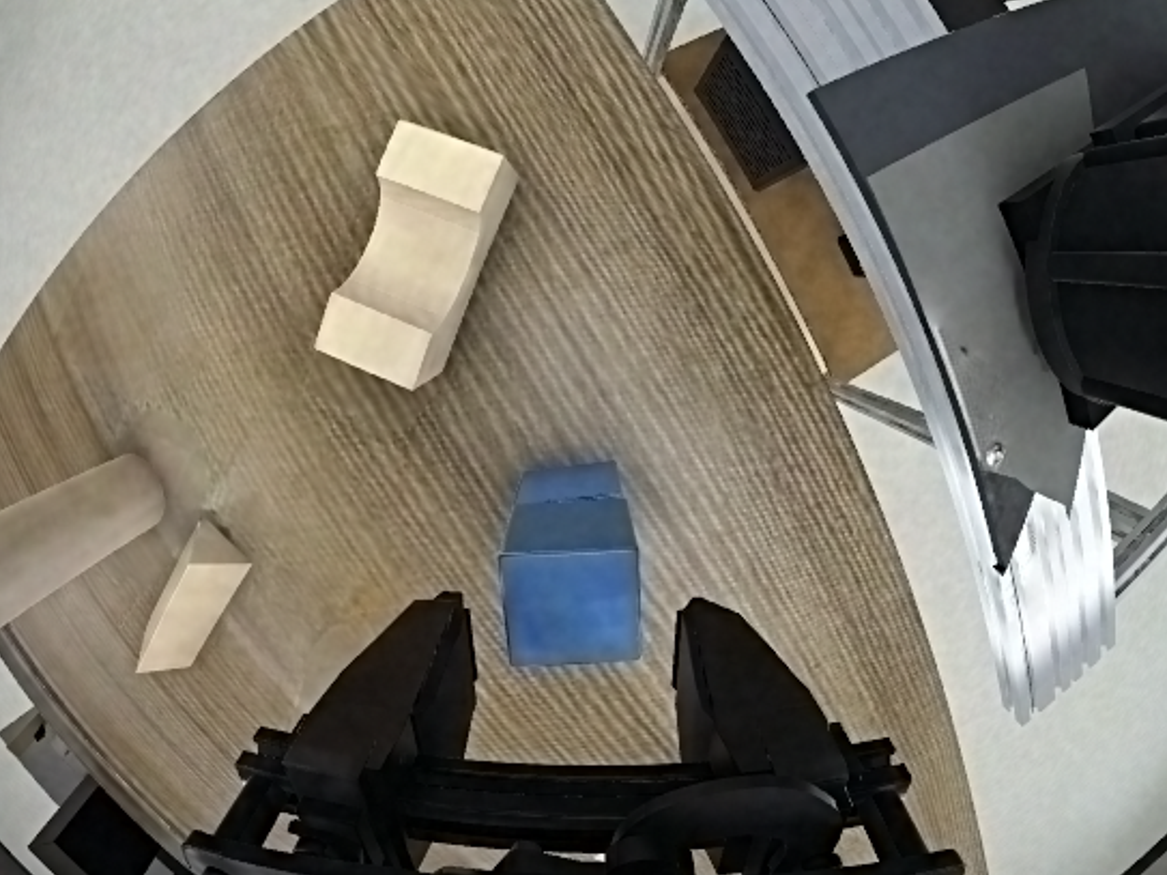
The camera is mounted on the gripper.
Not the length, the width: how wide is the blue block near <583, 542> (millimeters)? -> ~29 millimetres
